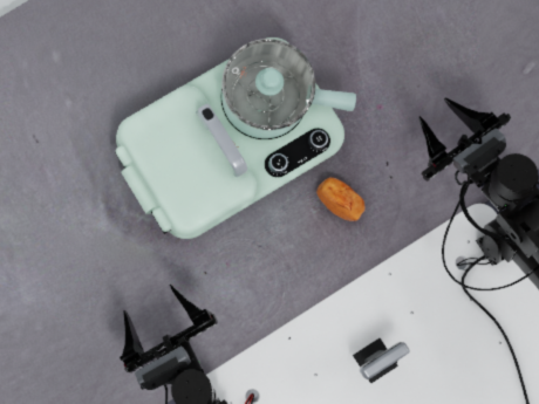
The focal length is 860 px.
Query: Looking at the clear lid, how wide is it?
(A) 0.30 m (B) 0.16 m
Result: B
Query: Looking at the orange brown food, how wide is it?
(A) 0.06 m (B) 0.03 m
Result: A
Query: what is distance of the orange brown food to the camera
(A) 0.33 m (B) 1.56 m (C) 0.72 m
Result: B
